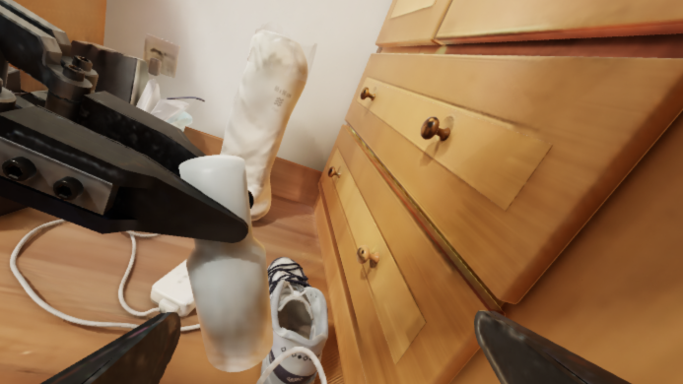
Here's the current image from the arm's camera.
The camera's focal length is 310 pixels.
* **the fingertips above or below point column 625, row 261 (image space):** below
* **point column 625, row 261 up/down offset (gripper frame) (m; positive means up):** -0.042
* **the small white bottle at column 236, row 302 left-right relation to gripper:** left
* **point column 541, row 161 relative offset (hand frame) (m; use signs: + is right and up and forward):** (0.179, 0.013, 0.187)
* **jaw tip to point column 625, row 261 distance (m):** 0.230
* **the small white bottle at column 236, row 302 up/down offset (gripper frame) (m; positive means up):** -0.015
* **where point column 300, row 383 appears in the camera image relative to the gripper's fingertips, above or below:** below
